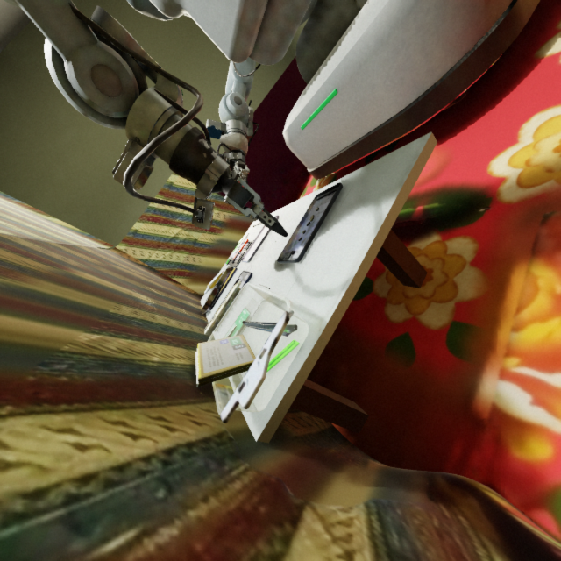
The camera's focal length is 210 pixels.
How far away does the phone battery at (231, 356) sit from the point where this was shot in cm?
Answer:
25.6
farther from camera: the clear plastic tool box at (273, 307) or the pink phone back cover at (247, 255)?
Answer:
pink phone back cover
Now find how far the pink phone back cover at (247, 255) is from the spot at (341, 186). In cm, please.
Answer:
33.0
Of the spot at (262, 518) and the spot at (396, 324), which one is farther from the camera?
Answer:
spot at (396, 324)
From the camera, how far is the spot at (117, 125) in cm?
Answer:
26.3
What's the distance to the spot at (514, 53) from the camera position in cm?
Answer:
41.0
